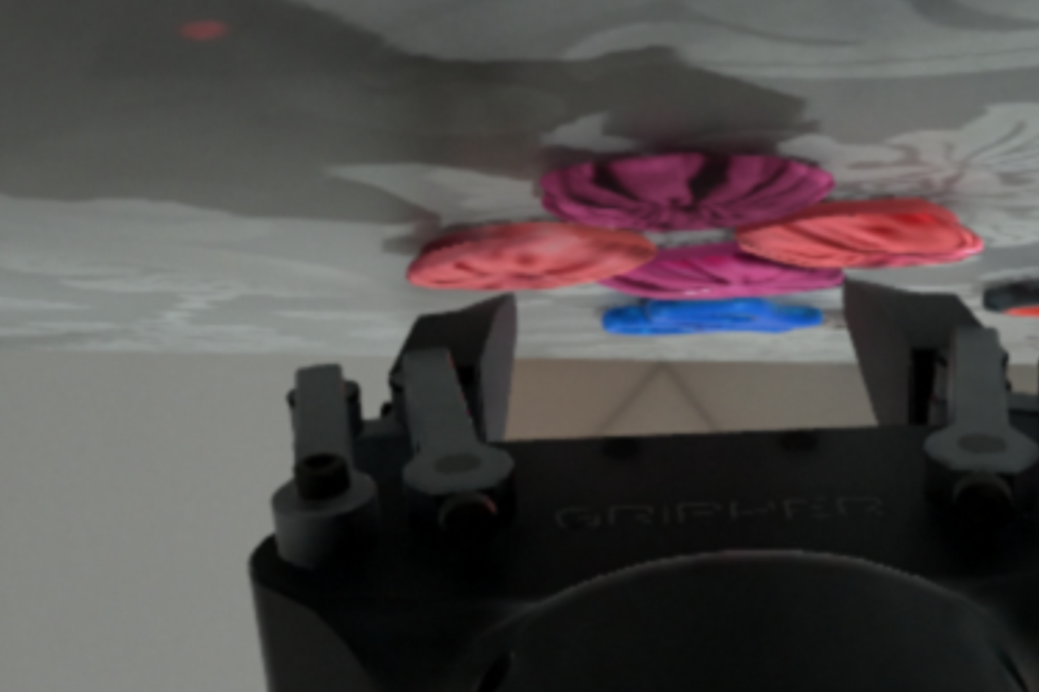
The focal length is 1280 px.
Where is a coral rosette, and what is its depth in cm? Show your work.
Position in the image: (834, 234)
Edge pixels: (736, 240), (969, 229)
Size in pixels = sqrt((969 - 736)**2 + (240 - 229)**2) = 233 px
Actual size ~ 4.5 cm
Distance = focal length * actual size / size in pixels = 1280 * 4.5 / 233 = 24.7 cm
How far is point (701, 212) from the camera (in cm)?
22.6
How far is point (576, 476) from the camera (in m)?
0.138
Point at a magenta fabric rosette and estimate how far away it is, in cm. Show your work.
Position in the image: (745, 184)
Edge pixels: (542, 201), (833, 182)
Size in pixels = sqrt((833 - 542)**2 + (201 - 182)**2) = 292 px
Actual size ~ 5.0 cm
Distance = focal length * actual size / size in pixels = 1280 * 5.0 / 292 = 21.9 cm
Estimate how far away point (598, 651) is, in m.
0.089
